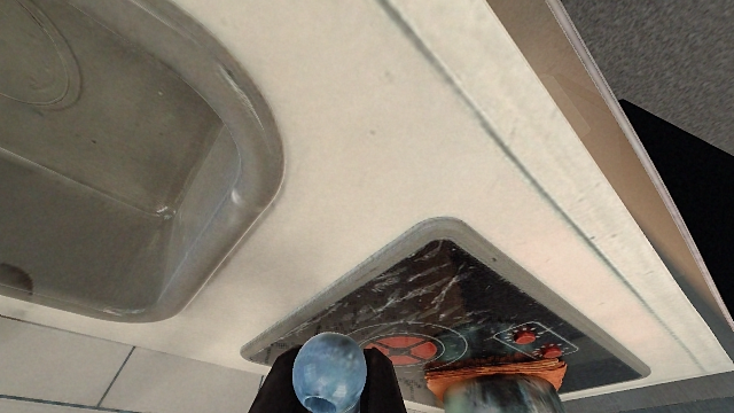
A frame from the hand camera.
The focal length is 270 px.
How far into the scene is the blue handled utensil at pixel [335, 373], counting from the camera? 0.075 meters.
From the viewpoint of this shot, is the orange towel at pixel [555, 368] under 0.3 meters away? Yes.
